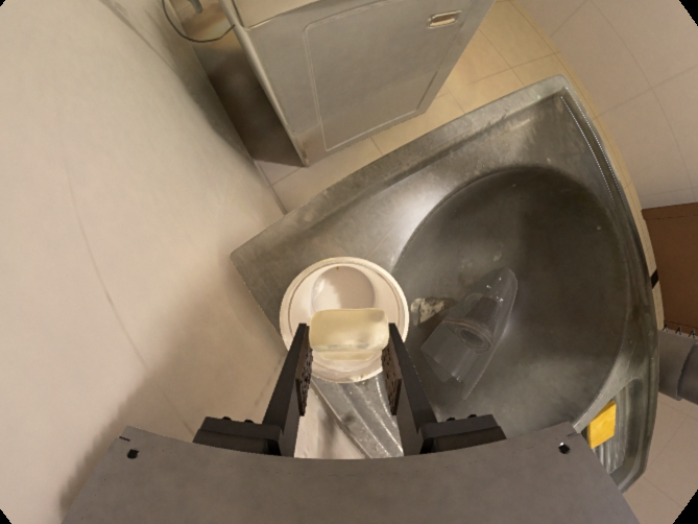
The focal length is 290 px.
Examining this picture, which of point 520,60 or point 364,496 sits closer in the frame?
point 364,496

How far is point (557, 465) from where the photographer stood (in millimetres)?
54

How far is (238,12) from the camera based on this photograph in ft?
0.914

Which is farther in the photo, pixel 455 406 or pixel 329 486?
pixel 455 406

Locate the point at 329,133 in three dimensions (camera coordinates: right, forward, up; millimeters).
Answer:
(-63, 880, 416)

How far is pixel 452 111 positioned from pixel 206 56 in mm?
1222

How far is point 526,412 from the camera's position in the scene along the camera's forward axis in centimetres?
45.3

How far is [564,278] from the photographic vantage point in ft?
1.586

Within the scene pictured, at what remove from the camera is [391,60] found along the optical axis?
59.2 cm

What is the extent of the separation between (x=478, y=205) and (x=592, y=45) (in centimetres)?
162.4

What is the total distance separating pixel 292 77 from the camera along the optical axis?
1.621 feet

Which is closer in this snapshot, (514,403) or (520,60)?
(514,403)

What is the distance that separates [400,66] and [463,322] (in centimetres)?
63.9

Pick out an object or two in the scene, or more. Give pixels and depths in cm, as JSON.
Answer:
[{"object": "smoky vacuum dust cup", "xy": [453, 350], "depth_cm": 44.6}, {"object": "cream soap bar", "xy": [343, 343], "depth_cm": 12.7}]

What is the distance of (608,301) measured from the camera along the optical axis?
15.73 inches

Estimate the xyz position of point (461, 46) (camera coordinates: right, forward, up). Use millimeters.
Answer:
(319, 619, 599)

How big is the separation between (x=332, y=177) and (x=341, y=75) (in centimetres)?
55.6

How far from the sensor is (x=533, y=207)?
1.503 feet
